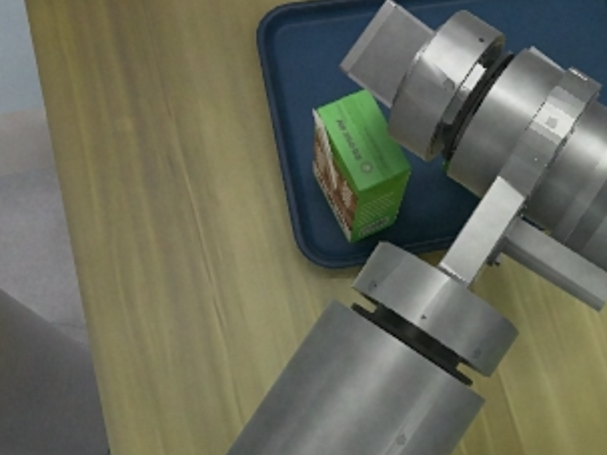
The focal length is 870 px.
distance camera to the point at (319,71)	0.68 meters.
the point at (347,155) depth (from camera)	0.55 meters.
the point at (371,433) depth (from camera)	0.26 meters.
dist the point at (347,155) to the point at (371,433)	0.31 meters.
dist the point at (375,169) to the point at (337,263)	0.10 meters.
the point at (403,3) distance to camera	0.69 meters.
